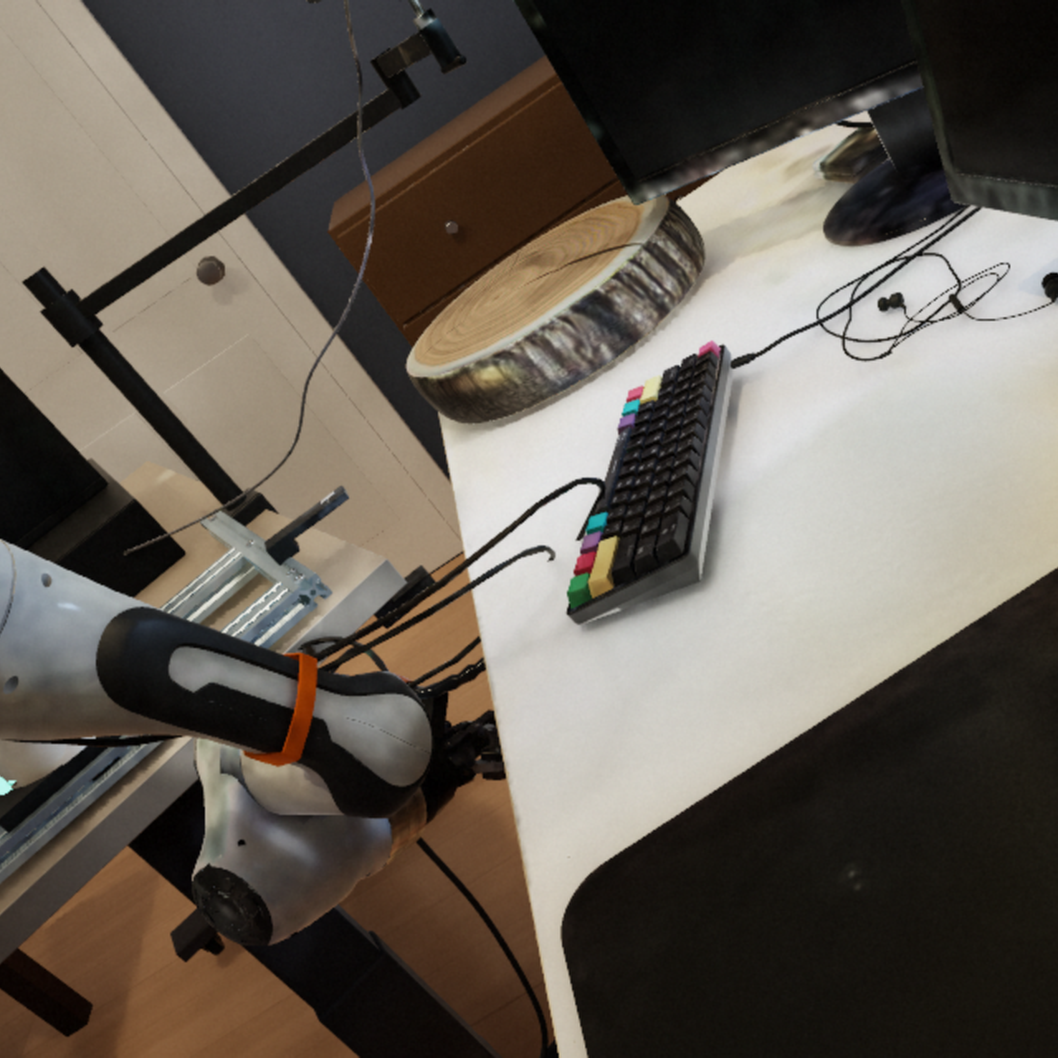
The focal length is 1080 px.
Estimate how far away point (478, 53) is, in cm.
240.0
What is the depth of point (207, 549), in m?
1.35
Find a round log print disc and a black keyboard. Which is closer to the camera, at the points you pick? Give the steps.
Round log print disc: at (490, 329), depth ≈ 114.9 cm
Black keyboard: at (635, 521), depth ≈ 75.3 cm
Depths: 75.3 < 114.9
Closer: black keyboard
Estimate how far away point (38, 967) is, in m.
2.07
